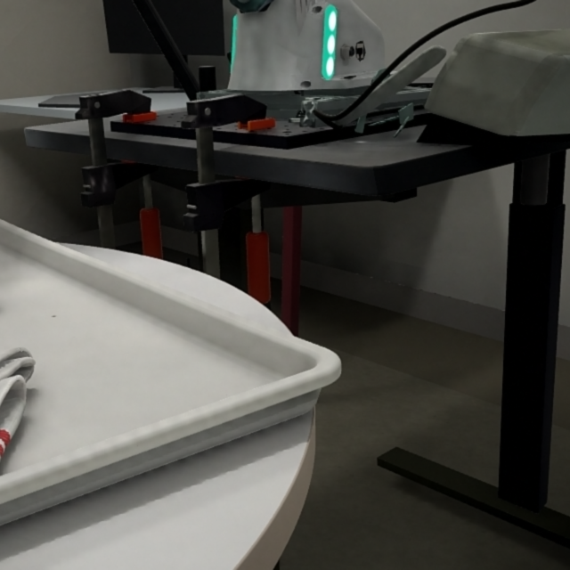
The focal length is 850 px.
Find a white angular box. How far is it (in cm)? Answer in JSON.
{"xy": [518, 107], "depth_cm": 74.1}
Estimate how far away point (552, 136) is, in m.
0.768
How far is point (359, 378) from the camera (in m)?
2.387
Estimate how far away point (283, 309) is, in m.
2.177
